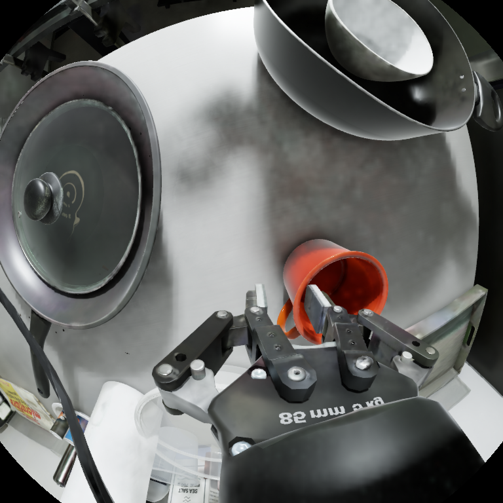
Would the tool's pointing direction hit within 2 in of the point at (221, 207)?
nope

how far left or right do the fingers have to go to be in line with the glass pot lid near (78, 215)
left: 20.6 cm

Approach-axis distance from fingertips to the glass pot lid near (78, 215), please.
3.1 cm

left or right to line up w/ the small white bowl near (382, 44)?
right

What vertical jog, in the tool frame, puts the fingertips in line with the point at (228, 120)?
up: 15.7 cm

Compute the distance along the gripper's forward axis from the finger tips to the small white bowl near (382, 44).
6.4 cm

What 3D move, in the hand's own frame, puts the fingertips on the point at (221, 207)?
left: 5.5 cm, up: 6.3 cm, forward: 7.4 cm

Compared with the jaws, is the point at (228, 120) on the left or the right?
left

